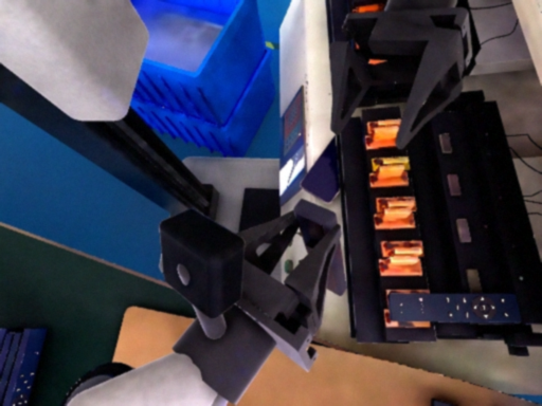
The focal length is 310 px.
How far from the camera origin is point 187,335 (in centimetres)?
20.5

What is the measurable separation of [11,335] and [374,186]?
25.43 inches

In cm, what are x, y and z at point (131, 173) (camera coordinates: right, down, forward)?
(-31.8, -6.7, 71.8)

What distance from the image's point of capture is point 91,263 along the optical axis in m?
0.581

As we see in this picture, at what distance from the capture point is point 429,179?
0.509 m

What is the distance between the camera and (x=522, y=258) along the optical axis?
1.326 feet

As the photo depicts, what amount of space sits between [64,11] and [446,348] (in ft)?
2.217

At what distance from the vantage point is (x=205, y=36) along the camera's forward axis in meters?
1.148

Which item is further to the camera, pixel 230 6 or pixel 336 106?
pixel 230 6

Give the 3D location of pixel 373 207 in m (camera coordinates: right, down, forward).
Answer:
(0.160, 0.007, 0.490)

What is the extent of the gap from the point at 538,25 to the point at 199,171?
1.041m

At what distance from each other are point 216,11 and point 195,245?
1.279m

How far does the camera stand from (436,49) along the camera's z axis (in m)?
0.233

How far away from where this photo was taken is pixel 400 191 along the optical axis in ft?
1.614

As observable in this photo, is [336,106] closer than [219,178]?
Yes

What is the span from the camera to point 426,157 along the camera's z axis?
1.713 feet

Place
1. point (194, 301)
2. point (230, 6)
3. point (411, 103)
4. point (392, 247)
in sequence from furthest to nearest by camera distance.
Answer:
point (230, 6)
point (392, 247)
point (411, 103)
point (194, 301)
